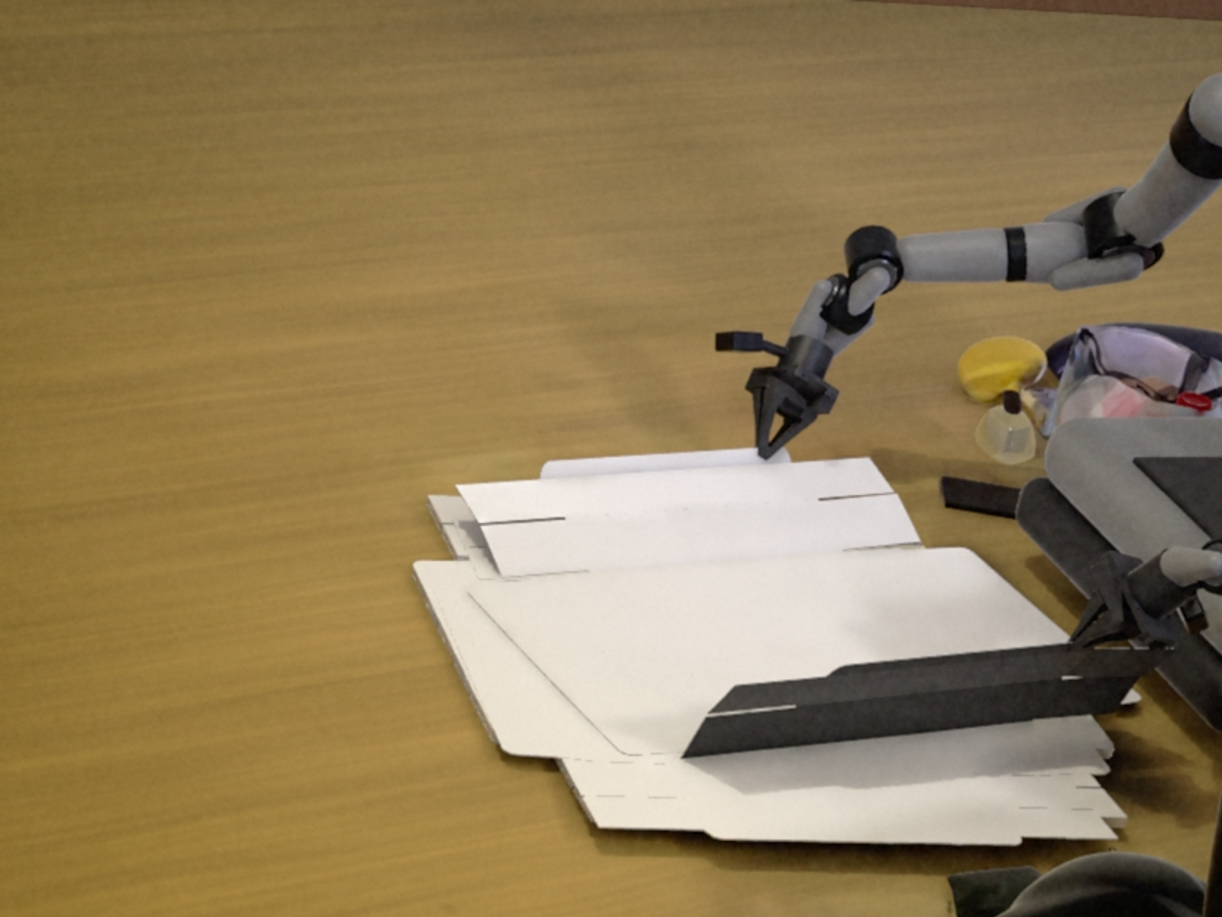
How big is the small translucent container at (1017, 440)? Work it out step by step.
Actual size ≈ 7.0 cm
Edges: (975, 440), (1029, 420)
Size in the image = √((1029 - 975)² + (440 - 420)²) = 58 px
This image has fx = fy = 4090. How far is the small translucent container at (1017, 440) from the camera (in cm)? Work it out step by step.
Depth = focal length × actual size / size in the image = 4090 × 7.0 / 58 = 493.6 cm
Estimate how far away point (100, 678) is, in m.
4.00
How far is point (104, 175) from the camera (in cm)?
514.1
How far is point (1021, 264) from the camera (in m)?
4.63
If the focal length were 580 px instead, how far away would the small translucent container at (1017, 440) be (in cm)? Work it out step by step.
Depth = focal length × actual size / size in the image = 580 × 7.0 / 58 = 70.0 cm
